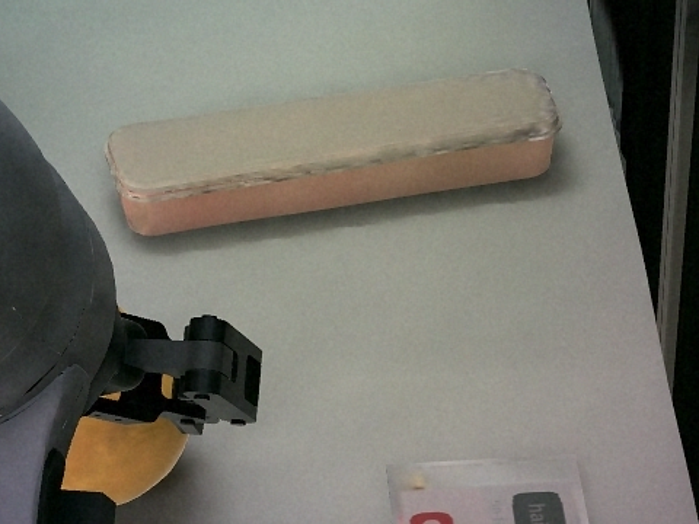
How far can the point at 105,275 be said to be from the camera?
760mm

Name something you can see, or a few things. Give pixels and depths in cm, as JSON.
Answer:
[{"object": "long case", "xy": [391, 185], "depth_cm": 111.8}]

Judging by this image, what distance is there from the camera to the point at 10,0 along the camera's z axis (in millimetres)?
1258

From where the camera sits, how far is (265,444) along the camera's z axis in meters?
1.004

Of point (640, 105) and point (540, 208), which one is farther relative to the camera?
point (640, 105)

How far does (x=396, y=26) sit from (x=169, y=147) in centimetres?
17.0

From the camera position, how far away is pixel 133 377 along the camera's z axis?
83.8 centimetres

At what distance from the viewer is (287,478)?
98.9 cm

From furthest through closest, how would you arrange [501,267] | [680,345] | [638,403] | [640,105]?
[640,105] → [680,345] → [501,267] → [638,403]

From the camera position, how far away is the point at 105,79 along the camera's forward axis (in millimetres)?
1203

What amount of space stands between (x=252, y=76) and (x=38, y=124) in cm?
10.1

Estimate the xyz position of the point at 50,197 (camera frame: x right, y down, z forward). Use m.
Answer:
(-0.077, -0.017, 0.678)

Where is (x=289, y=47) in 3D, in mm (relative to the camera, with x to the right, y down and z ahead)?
(-28, -99, 1222)

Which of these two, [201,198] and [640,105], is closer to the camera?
[201,198]

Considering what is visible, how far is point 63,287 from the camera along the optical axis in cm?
71.6

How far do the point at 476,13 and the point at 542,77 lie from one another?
0.107 m

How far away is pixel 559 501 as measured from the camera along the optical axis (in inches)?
38.32

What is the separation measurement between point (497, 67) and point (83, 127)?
190 millimetres
